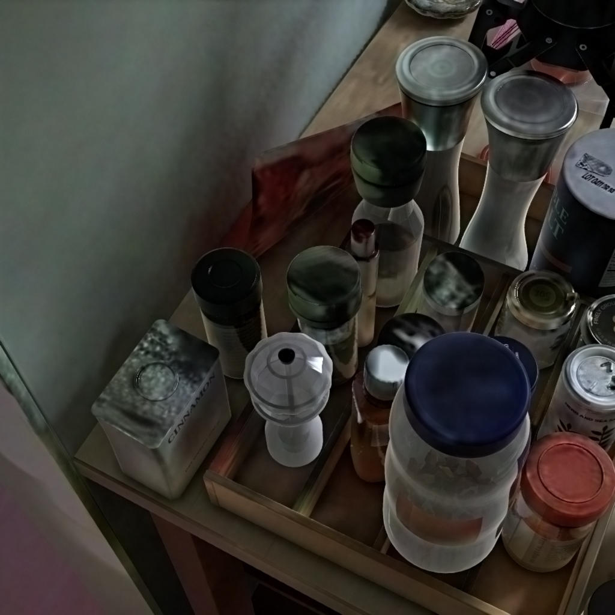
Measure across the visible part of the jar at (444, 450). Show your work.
Real size: about 7.4 cm
Edge pixels: (388, 445), (526, 459)
Size in pixels = sqrt((526 - 388)^2 + (459 - 445)^2) = 139 px
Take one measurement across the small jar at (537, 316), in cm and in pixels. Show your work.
Real size: about 5.1 cm
Edge pixels: (504, 301), (568, 330)
Size in pixels = sqrt((568 - 504)^2 + (330 - 301)^2) = 70 px
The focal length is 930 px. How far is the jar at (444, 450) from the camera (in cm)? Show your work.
Depth = focal length * real size / size in pixels = 930 * 7.4 / 139 = 49.5 cm
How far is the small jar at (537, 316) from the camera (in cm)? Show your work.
Depth = focal length * real size / size in pixels = 930 * 5.1 / 70 = 67.8 cm
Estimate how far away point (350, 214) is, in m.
0.837
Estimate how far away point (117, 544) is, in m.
0.872
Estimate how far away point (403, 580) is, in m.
0.622
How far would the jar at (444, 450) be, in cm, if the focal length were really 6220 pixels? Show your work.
Depth = focal length * real size / size in pixels = 6220 * 7.4 / 139 = 331.1 cm
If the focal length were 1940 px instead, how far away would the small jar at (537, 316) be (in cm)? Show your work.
Depth = focal length * real size / size in pixels = 1940 * 5.1 / 70 = 141.3 cm
